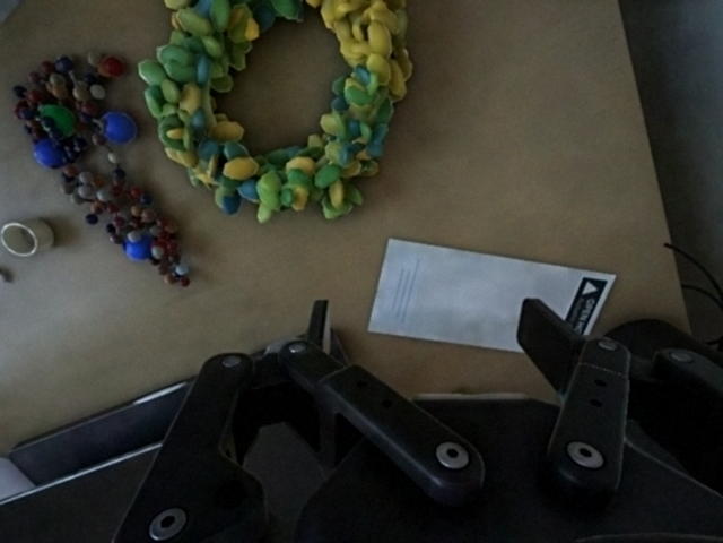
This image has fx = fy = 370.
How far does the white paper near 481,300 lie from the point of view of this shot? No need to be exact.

0.34 m

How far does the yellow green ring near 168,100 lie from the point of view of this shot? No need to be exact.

0.24 m

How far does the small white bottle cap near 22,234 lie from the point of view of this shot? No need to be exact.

0.30 m

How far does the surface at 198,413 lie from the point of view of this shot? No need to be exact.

0.09 m

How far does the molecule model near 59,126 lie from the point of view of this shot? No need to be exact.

0.26 m

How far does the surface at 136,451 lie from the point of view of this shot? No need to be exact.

0.29 m

